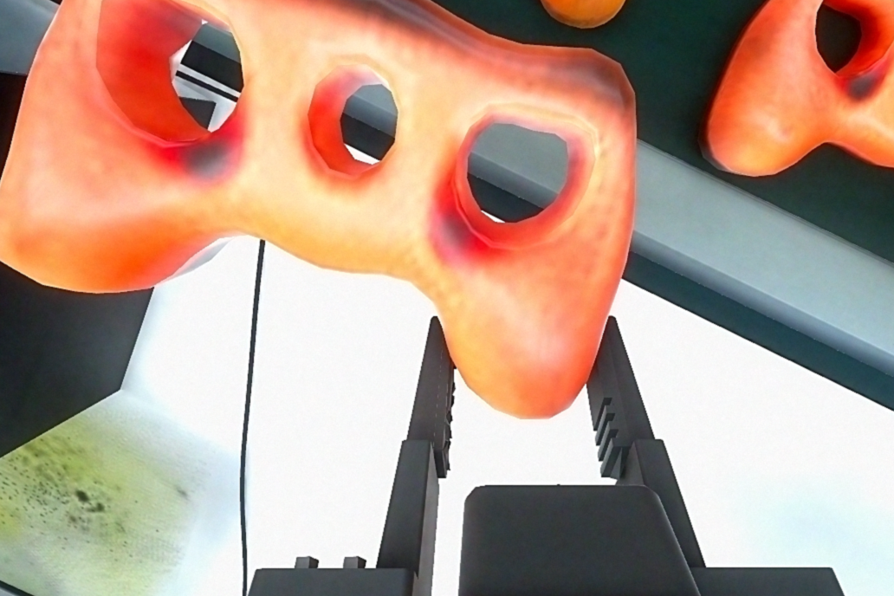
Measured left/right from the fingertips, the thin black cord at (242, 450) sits 150 mm left.
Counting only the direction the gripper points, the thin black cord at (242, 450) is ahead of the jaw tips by 42 mm.
